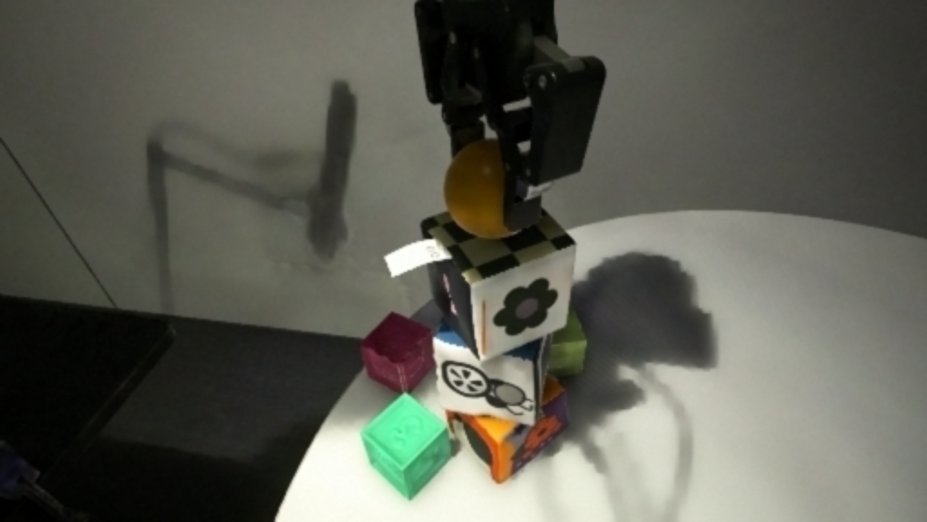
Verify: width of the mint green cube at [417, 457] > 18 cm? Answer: Nope
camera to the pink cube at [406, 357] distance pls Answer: About 50.0 cm
